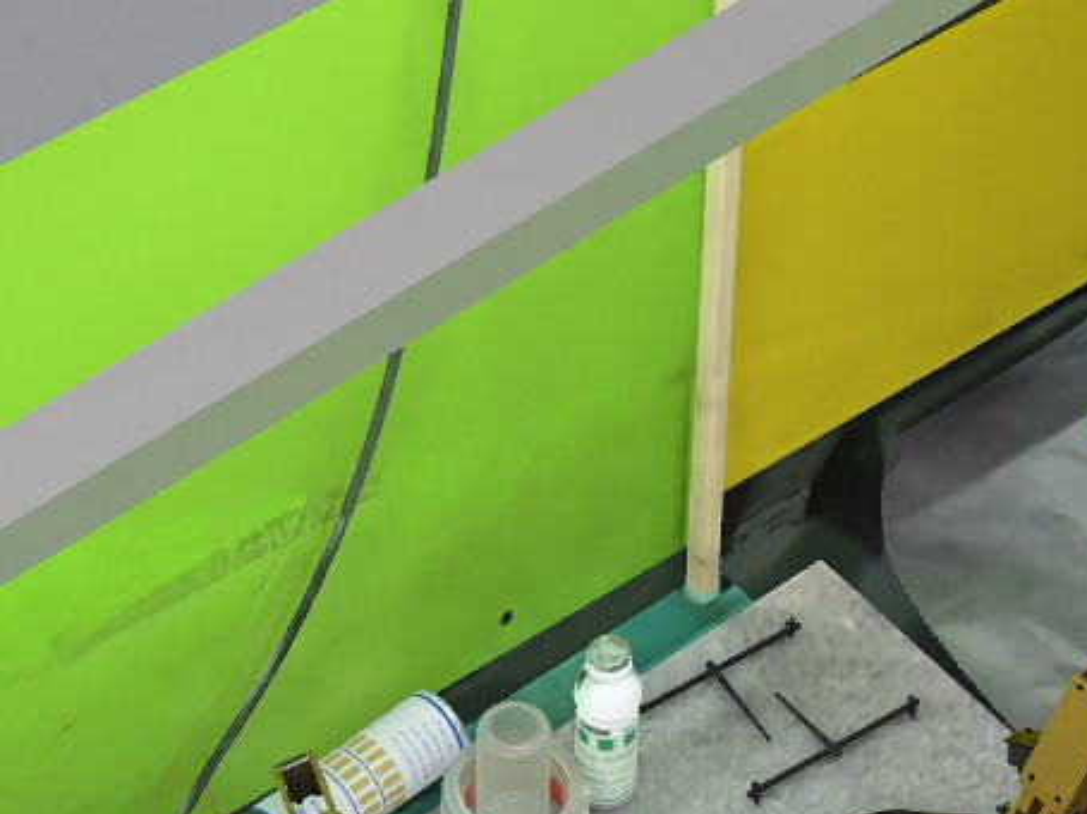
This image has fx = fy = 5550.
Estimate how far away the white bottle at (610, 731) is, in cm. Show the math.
Actual size ≈ 4.2 cm
Endpoints: (577, 731), (636, 731)
Size in the image = 636 − 577 = 59 px
Depth = focal length × actual size ÷ size in the image = 5550 × 4.2 ÷ 59 = 395.1 cm
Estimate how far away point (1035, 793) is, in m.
3.603
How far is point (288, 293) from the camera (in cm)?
272.0
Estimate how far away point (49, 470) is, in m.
2.639
